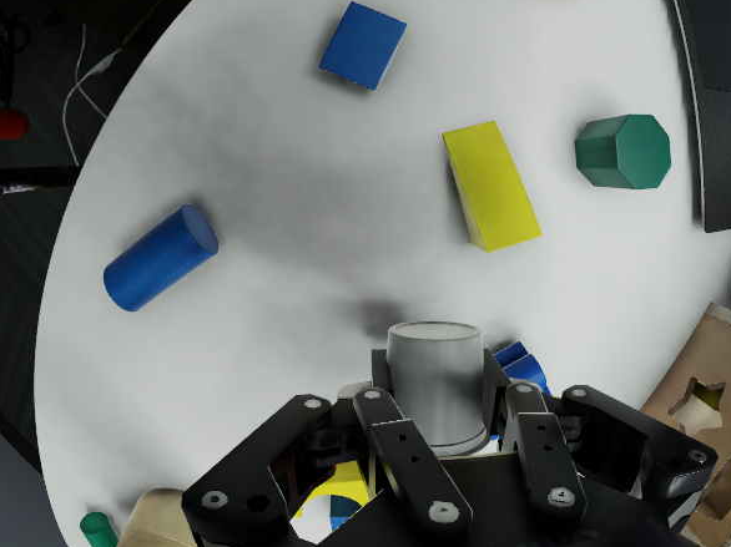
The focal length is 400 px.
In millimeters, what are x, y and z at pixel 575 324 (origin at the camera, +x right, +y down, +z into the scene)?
(126, 32, 217)

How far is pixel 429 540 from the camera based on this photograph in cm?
6.3

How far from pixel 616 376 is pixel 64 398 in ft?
1.274

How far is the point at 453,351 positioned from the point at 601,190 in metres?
0.143

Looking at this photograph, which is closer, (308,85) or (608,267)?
(308,85)

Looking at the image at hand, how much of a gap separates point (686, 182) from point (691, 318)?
9.9 cm

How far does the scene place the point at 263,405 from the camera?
0.225 metres

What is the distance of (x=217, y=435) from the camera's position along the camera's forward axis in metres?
0.231

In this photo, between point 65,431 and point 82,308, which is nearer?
point 82,308

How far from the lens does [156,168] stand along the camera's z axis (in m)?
0.194

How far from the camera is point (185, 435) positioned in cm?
23.1

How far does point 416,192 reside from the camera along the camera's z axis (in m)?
0.199

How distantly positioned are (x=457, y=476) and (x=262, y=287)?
150 millimetres

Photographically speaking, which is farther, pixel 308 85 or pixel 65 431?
pixel 65 431

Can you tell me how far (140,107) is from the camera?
0.185 meters

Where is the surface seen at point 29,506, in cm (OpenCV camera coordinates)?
(-116.4, 79.3, 86.9)

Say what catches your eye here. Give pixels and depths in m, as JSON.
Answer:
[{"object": "blue cylinder block", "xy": [190, 227], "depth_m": 0.175}, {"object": "blue small block", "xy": [361, 30], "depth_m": 0.162}, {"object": "green octagonal block", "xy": [614, 161], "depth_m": 0.159}, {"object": "yellow wedge block", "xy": [482, 178], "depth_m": 0.185}]

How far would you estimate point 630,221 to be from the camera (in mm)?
203
